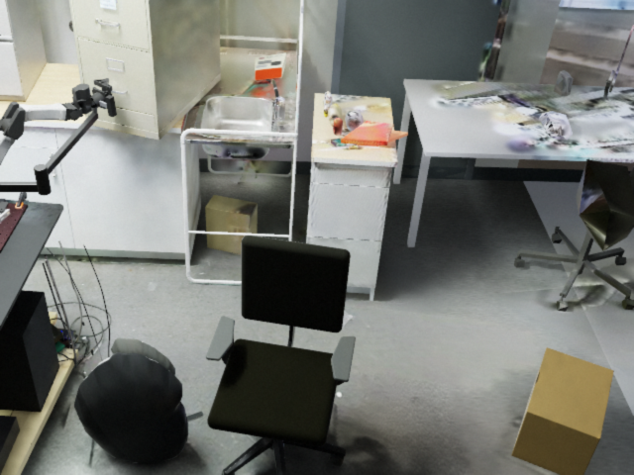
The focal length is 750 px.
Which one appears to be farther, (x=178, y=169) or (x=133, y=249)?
(x=133, y=249)

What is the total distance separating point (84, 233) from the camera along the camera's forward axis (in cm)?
400.8

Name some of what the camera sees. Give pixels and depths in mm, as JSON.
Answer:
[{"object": "chair", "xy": [305, 298], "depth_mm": 2972}, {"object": "black backpack", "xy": [122, 401], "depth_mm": 2920}]

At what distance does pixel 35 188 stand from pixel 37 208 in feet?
3.273

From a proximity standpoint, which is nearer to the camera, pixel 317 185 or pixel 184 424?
pixel 184 424

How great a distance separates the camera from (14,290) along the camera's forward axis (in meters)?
2.818

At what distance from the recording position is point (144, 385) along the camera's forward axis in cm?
289.3

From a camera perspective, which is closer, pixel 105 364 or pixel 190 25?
pixel 105 364

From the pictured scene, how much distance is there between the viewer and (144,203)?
389.6 centimetres

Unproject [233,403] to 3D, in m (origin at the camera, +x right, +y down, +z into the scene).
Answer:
(-0.314, 0.623, 2.835)

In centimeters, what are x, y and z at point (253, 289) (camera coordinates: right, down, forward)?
(-25.3, 20.6, 298.8)

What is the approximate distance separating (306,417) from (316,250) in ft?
2.033

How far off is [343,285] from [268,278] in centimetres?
29.1

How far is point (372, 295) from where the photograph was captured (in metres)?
4.032

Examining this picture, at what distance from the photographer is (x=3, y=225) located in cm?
310.3

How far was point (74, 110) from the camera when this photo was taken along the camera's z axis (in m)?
3.169

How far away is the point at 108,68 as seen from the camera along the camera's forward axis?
11.036 ft

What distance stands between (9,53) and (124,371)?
5.538 ft
